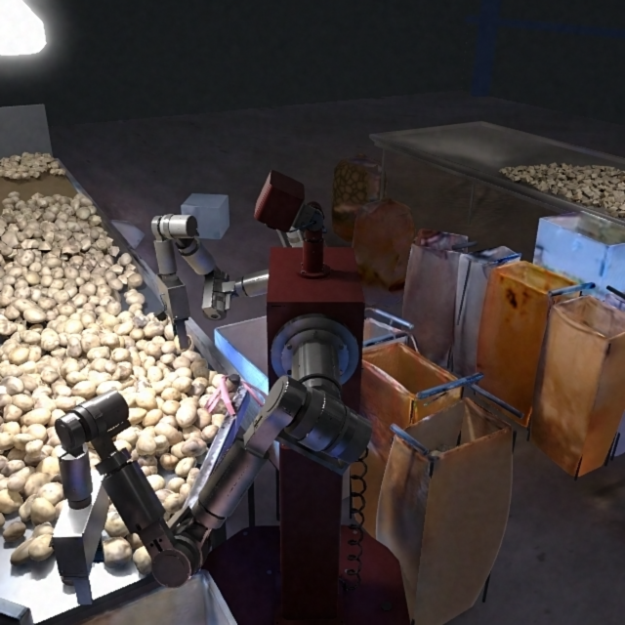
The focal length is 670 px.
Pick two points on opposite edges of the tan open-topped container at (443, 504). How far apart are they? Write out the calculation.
Physical span ≈ 37.2 cm
Opposite edges: (378, 503), (507, 519)
Span in pixels = √((507 − 378)² + (519 − 503)²) = 130 px
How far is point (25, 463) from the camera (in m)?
1.479
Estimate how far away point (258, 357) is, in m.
2.113
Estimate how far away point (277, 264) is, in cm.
133.4
